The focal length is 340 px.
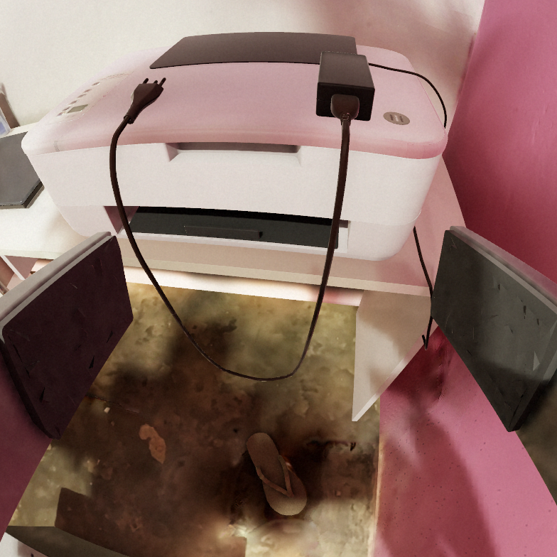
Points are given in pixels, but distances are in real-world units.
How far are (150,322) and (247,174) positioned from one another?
3.272ft

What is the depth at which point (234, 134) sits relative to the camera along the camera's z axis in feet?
0.79

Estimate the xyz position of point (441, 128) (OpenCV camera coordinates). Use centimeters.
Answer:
(13.7, -12.8, 24.4)

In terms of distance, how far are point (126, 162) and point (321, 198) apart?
17.6cm

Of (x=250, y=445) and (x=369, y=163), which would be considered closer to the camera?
(x=369, y=163)

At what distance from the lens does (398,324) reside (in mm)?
584

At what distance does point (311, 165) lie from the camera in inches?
10.02

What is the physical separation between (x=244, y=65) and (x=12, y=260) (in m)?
0.53

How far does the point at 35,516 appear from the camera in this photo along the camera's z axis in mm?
709

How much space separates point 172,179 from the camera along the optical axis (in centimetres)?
28.4

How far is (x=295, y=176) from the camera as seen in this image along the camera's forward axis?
0.873 feet

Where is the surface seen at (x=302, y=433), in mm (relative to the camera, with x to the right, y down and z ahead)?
(69, 450, 914)

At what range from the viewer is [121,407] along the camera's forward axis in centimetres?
95.7

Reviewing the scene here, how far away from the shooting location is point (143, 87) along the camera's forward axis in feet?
0.86

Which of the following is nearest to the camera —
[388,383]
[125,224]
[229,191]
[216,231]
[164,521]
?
[125,224]

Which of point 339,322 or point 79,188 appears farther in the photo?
point 339,322

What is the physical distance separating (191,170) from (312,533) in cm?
92.6
